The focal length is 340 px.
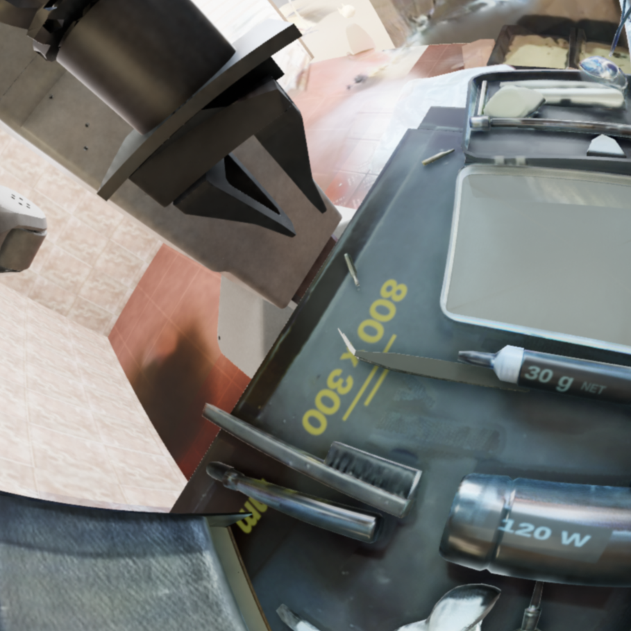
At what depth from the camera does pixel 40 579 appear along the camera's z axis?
0.220ft

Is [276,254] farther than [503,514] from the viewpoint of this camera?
Yes

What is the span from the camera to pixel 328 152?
1.59 m

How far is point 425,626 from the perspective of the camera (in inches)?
4.16

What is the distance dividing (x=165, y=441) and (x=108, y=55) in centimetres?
156.7

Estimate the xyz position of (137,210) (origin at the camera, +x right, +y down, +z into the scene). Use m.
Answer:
(-0.168, -0.099, 0.285)

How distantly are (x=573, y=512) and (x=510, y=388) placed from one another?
73mm

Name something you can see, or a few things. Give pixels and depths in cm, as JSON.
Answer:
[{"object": "thermal paste syringe", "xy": [563, 375], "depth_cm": 12.5}, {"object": "small white crumpled tissue", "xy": [445, 624], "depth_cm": 9.7}, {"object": "slender grey tube", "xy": [346, 522], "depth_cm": 15.1}]

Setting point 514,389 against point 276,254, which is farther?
point 276,254

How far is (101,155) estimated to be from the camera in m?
0.24

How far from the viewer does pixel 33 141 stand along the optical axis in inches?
7.56

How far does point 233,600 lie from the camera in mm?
129

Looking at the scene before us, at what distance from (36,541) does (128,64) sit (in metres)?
0.18

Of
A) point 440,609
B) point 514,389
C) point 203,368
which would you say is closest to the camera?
point 440,609

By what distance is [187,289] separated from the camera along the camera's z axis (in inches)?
68.66

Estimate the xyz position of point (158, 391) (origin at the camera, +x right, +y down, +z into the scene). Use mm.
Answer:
(-761, 374, 1535)

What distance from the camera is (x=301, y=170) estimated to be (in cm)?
14.9

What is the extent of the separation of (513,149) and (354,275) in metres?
0.13
